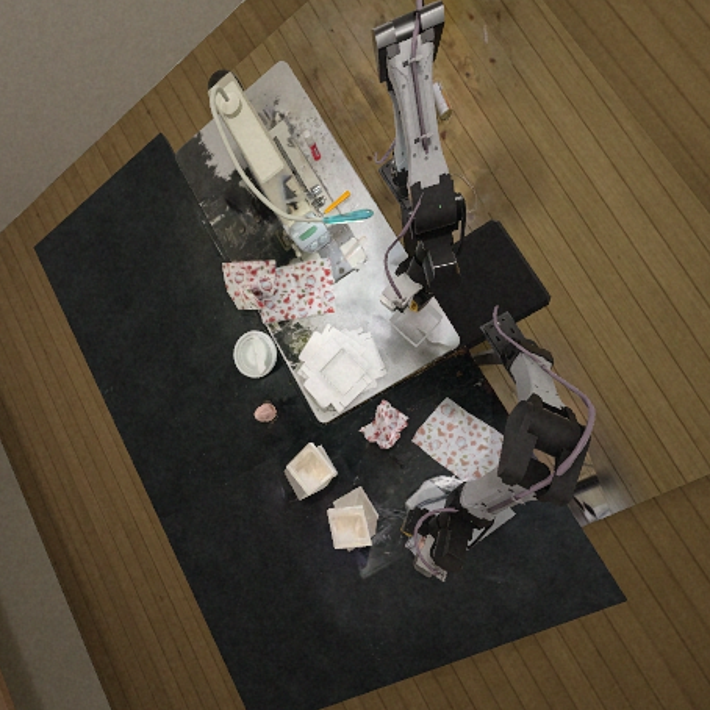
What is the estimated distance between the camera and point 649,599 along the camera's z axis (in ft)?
4.26

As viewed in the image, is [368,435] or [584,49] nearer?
[368,435]

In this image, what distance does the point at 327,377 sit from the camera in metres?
0.89

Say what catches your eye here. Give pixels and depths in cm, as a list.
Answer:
- crumpled festive tissue (382, 432): 88.0 cm
- flat white cardboard (326, 388): 88.8 cm
- white lid (252, 344): 97.6 cm
- flat festive tissue sheet (479, 451): 82.4 cm
- sewing machine (254, 141): 70.5 cm

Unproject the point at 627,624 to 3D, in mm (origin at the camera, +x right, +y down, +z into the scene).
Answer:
(1232, 1221, 1311)

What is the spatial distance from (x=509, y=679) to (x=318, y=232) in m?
2.17

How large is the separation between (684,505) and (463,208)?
5.707ft

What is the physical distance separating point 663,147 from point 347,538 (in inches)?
81.31

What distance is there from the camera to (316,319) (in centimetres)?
91.5

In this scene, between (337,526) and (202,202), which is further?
(202,202)

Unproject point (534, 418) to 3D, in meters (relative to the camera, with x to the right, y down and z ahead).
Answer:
(0.260, 0.093, 0.433)

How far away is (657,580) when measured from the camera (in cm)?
129.8

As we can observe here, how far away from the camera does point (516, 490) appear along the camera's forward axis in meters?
0.44

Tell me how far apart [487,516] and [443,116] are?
1.80 meters

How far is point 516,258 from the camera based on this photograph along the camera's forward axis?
1.03m

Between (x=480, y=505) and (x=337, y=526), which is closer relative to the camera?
(x=480, y=505)

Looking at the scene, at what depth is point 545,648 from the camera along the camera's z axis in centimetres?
137.0

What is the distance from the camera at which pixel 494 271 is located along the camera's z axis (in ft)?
3.43
